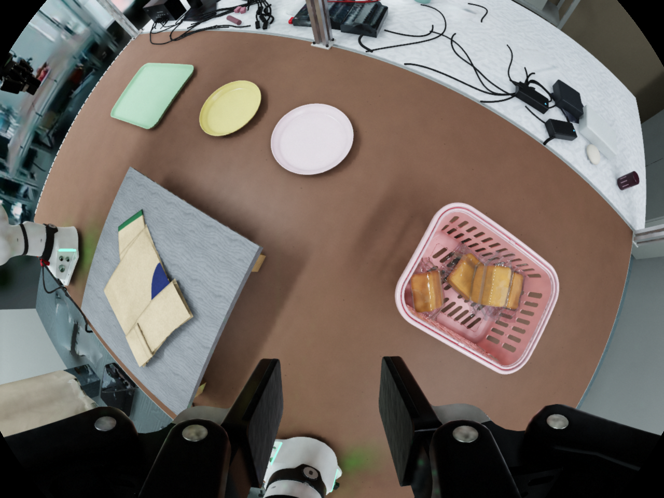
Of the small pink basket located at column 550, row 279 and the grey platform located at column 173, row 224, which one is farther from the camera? the grey platform
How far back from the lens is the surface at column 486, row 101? ~21 inches
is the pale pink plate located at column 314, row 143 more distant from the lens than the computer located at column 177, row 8 no
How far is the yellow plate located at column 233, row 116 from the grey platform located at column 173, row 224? ~13 inches
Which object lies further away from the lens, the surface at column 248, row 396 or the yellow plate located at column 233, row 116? the yellow plate located at column 233, row 116
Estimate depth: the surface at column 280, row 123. ~22 inches
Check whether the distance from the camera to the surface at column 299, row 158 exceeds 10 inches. yes
